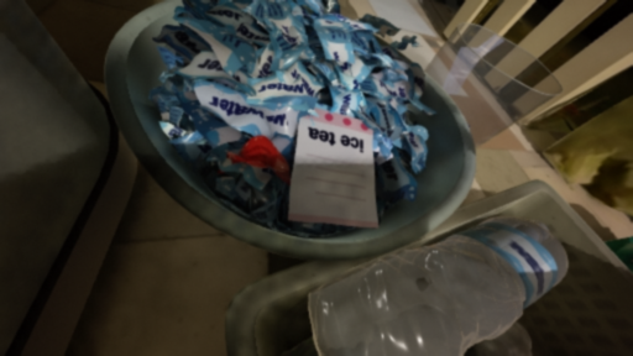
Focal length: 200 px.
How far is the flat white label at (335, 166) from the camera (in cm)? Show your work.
Real size ≈ 7.9 cm
Edge pixels: (294, 163), (374, 170)
Apparent size = √((374 - 294)² + (170 - 163)²) = 80 px
Depth = focal length · real size / apparent size = 200 · 7.9 / 80 = 19.8 cm
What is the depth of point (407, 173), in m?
0.231
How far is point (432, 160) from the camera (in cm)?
30.0
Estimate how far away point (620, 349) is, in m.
0.241
